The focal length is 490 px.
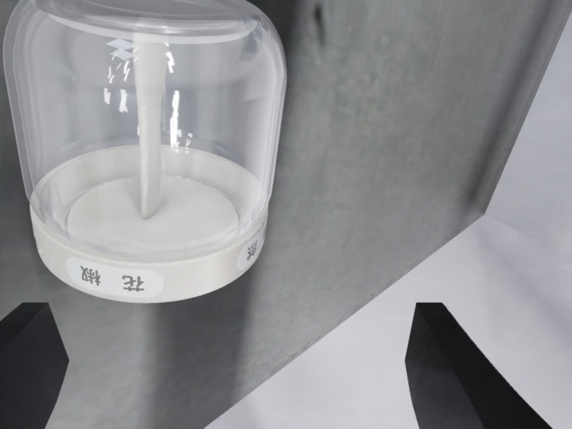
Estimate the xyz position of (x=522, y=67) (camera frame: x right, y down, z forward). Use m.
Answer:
(0.275, -0.171, 0.570)

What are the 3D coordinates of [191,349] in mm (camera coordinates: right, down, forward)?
(-60, 85, 311)

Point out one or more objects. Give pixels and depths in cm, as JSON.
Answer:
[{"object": "clear lidded container", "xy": [174, 110], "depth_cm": 11.6}]

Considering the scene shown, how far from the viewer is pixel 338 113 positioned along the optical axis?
31.6 centimetres

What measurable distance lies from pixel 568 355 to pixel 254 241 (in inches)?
19.13

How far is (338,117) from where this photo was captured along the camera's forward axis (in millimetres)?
318

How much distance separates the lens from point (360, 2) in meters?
0.28

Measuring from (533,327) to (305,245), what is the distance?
13.11 inches

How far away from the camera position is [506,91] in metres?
0.57

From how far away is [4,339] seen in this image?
0.10m

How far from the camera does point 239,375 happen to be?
378 millimetres

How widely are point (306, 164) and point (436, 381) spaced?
0.738ft

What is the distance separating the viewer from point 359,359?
460 millimetres

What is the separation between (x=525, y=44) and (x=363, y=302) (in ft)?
1.10

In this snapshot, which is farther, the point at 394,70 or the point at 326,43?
the point at 394,70

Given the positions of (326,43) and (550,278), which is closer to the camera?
(326,43)

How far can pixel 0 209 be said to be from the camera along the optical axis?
0.575 ft
